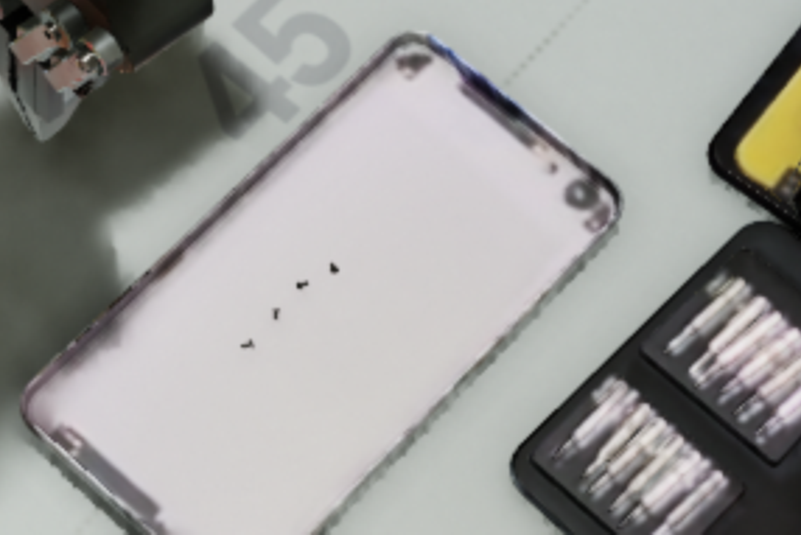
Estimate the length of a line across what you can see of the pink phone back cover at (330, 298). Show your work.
Physical size ≈ 15.4 cm
Opposite edges: (117, 512), (523, 106)
Size in pixels = sqrt((523 - 117)^2 + (512 - 106)^2) = 574 px
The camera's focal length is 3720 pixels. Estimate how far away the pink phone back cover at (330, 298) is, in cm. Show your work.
Depth = focal length * physical size / size in pixels = 3720 * 15.4 / 574 = 99.8 cm
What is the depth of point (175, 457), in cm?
92.5
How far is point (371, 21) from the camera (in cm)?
98.7
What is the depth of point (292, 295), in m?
0.946
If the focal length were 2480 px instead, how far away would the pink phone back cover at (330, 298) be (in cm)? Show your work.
Depth = focal length * physical size / size in pixels = 2480 * 15.4 / 574 = 66.5 cm
